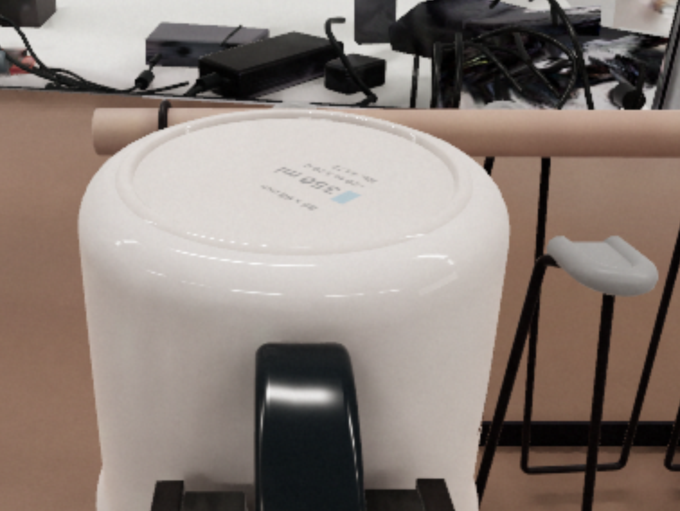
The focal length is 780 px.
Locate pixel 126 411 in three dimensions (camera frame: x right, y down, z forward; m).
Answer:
(-0.041, 0.030, 0.148)

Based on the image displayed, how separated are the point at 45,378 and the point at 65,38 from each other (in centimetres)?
77.3

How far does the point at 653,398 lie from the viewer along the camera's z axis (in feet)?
1.334

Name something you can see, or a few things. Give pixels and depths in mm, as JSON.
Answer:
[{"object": "white cup", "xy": [232, 366], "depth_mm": 130}]

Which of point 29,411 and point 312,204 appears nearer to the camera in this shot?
point 312,204

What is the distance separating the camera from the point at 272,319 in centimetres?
12.5

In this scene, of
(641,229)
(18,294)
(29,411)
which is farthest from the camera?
(641,229)

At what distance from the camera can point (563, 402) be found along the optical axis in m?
0.400

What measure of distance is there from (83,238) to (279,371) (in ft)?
0.167

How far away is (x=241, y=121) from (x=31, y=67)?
2.645ft

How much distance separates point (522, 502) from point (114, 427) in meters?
0.231

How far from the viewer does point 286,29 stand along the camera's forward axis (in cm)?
110.8

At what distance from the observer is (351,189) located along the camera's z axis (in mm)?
154

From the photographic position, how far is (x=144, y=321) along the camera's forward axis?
0.437ft

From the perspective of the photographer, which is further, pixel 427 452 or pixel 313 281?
pixel 427 452

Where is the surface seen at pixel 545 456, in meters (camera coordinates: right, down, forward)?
(0.091, 0.090, 0.366)

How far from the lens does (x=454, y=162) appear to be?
0.164m

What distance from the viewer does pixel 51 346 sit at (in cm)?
41.4
